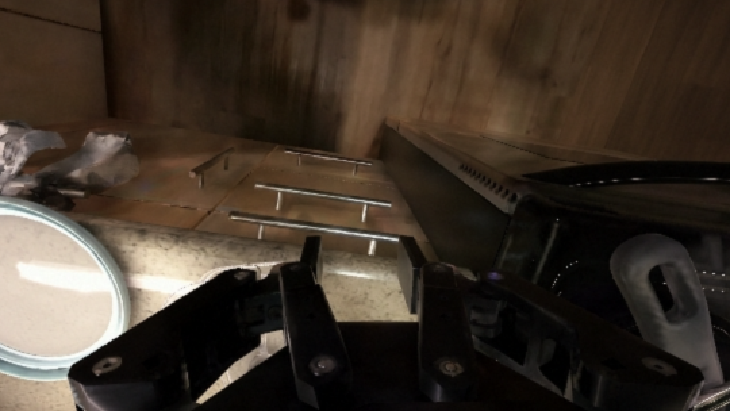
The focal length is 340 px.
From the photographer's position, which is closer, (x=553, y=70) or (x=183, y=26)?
(x=183, y=26)

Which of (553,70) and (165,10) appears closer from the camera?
(165,10)

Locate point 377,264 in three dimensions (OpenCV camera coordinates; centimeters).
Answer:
(1.1, 5.6, 32.1)

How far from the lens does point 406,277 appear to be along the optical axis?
0.15 meters

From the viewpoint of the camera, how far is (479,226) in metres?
0.35

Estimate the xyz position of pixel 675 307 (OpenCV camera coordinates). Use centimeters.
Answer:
(14.5, 4.8, 16.9)

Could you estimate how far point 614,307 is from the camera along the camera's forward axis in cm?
28.9

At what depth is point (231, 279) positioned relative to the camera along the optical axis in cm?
11.1

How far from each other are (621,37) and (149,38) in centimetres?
141.9

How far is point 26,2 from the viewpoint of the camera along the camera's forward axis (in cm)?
65.1

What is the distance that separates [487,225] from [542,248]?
0.08 meters

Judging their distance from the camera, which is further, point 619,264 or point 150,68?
point 150,68

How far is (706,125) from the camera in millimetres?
1207

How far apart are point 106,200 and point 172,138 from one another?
46.1 cm

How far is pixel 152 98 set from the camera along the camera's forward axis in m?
1.03

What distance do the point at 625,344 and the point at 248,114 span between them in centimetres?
113.1

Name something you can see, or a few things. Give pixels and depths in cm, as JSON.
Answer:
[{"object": "round disc", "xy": [20, 312], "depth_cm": 29.7}, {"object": "drawer", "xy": [296, 164], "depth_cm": 80.6}]

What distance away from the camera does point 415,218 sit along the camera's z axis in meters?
0.58
